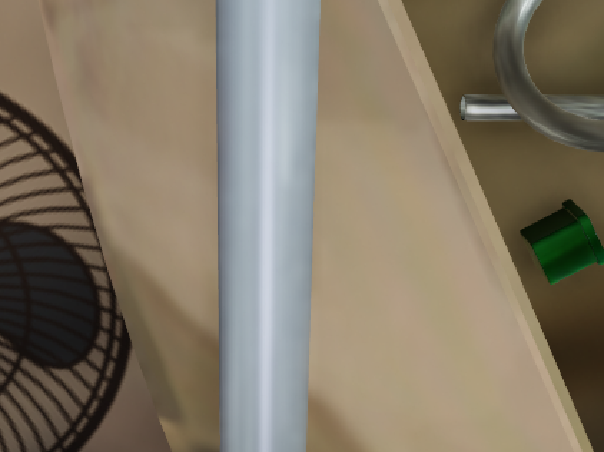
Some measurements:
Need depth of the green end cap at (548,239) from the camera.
27.4 cm
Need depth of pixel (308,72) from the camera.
7.9 cm
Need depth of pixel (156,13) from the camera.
17.0 cm
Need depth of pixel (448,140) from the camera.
13.6 cm
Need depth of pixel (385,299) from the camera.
16.1 cm
